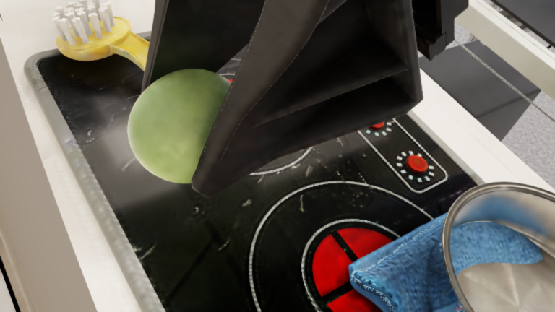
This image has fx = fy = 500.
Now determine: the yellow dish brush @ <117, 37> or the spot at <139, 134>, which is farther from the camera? Looks like the yellow dish brush @ <117, 37>.
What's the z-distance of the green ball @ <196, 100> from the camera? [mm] About 159 mm.
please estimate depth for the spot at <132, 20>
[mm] Looks like 319 mm.
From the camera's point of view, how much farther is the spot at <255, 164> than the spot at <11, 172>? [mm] The spot at <255, 164> is 142 mm farther back.
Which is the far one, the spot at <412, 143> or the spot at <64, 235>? The spot at <412, 143>.
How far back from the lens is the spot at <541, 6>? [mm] Maybe 449 mm.
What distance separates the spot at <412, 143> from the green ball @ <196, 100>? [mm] Close to 170 mm.
